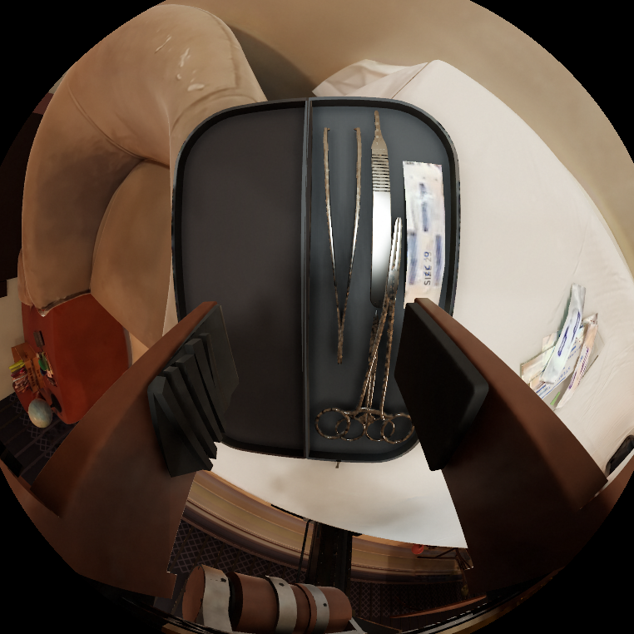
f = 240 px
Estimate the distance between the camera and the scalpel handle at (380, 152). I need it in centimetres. 11.9 cm
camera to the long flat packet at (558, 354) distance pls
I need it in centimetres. 13.3 cm
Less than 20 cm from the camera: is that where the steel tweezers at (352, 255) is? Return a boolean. true
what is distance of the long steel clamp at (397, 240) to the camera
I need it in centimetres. 13.0 cm
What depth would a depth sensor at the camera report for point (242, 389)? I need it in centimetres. 17.4 cm
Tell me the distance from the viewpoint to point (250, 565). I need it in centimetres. 89.5 cm
